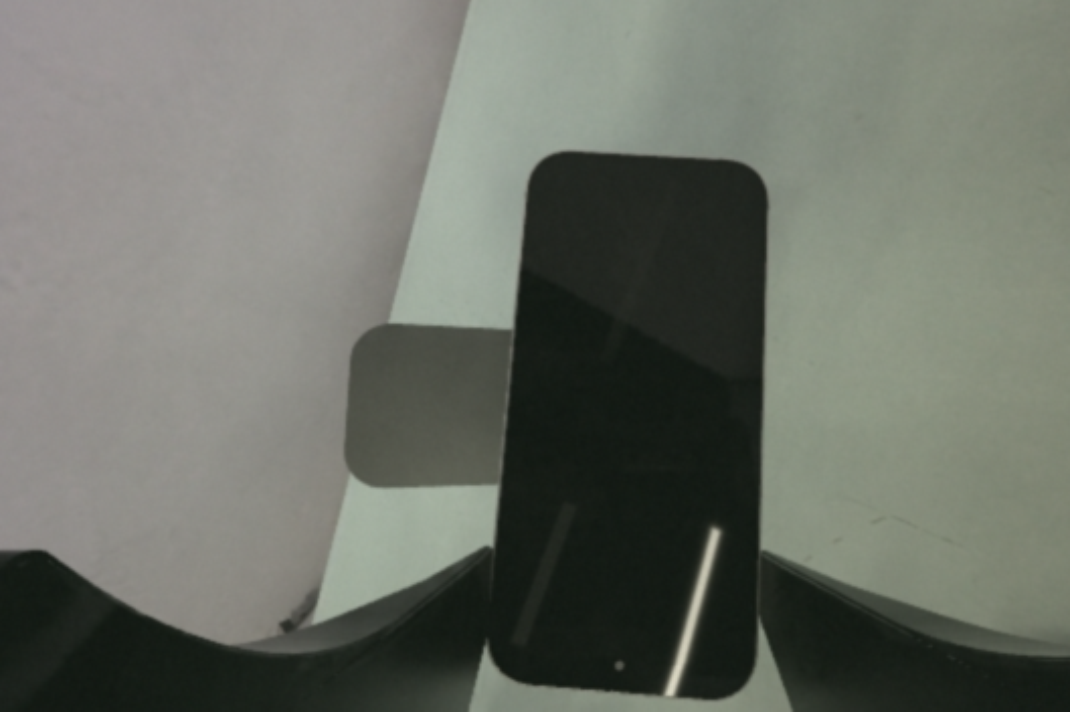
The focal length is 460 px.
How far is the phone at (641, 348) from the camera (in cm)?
12.4
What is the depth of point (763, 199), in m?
0.133
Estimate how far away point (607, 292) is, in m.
0.130
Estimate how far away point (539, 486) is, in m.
0.125
